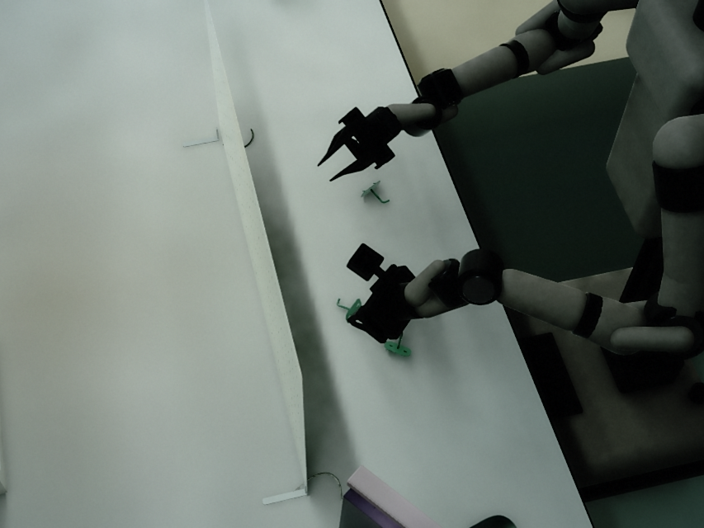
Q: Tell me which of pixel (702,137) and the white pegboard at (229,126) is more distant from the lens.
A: the white pegboard at (229,126)
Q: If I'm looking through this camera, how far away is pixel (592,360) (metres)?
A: roughly 2.36 m
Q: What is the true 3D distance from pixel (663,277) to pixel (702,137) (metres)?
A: roughly 0.22 m
